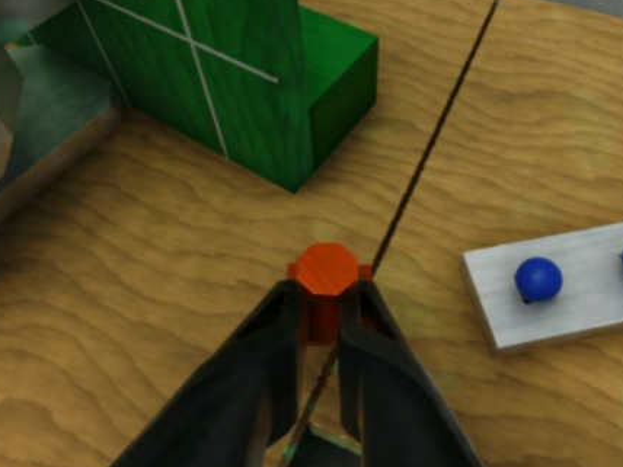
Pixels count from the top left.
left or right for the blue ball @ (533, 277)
right
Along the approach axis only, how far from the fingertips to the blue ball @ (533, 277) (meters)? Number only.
0.015
